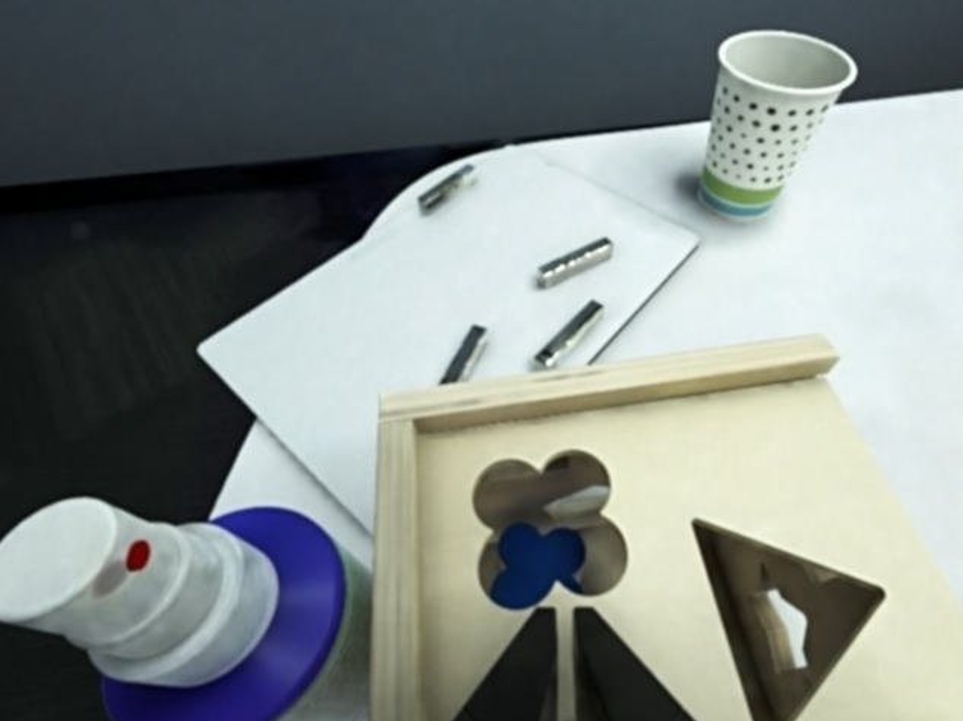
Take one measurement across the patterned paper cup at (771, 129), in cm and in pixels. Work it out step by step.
Real size ≈ 7.6 cm
Endpoints: (715, 93), (804, 150)
Apparent size = √((804 - 715)² + (150 - 93)²) = 106 px
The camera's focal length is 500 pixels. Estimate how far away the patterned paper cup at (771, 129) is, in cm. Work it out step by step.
Depth = focal length · real size / apparent size = 500 · 7.6 / 106 = 35.8 cm
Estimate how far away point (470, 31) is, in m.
1.424
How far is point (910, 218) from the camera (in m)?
0.414
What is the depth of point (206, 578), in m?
0.093
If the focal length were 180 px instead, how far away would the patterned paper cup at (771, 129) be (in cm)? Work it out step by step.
Depth = focal length · real size / apparent size = 180 · 7.6 / 106 = 12.9 cm
